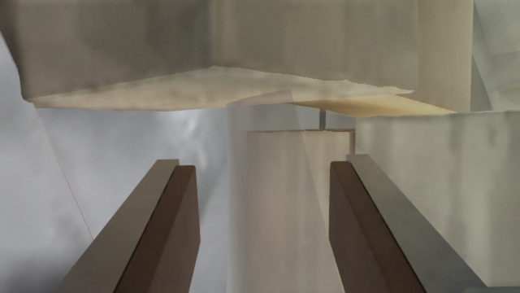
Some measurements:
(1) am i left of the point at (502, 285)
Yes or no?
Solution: Yes.
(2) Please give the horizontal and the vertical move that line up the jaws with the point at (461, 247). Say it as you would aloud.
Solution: Right forty-seven millimetres, down twenty-one millimetres.
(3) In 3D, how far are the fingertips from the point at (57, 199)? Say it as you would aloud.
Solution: Forty-six millimetres.
